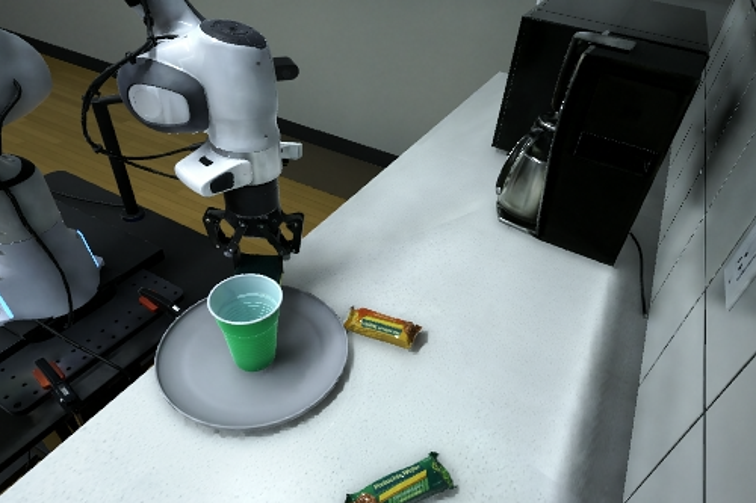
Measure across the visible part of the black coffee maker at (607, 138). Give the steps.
True size ~ 22.2 cm
Edges: (555, 114), (662, 163)
Size in the image = sqrt((662 - 555)**2 + (163 - 114)**2) = 118 px
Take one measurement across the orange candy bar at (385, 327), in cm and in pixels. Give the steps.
True size ~ 11.4 cm
Edges: (346, 316), (415, 337)
Size in the image = sqrt((415 - 346)**2 + (337 - 316)**2) = 72 px
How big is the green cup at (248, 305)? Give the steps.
True size ~ 12.8 cm
Edges: (233, 276), (274, 357)
Size in the image = sqrt((274 - 233)**2 + (357 - 276)**2) = 91 px
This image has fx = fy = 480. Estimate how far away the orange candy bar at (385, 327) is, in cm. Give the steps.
Depth = focal length * true size / size in the image = 480 * 11.4 / 72 = 76.0 cm
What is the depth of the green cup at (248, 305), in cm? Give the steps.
Depth = focal length * true size / size in the image = 480 * 12.8 / 91 = 67.5 cm
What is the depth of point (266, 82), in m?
0.558
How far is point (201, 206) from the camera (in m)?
2.420
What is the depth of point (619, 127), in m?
0.810
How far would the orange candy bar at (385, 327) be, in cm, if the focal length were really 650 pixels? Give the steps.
Depth = focal length * true size / size in the image = 650 * 11.4 / 72 = 102.9 cm
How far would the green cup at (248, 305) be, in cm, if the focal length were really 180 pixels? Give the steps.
Depth = focal length * true size / size in the image = 180 * 12.8 / 91 = 25.3 cm
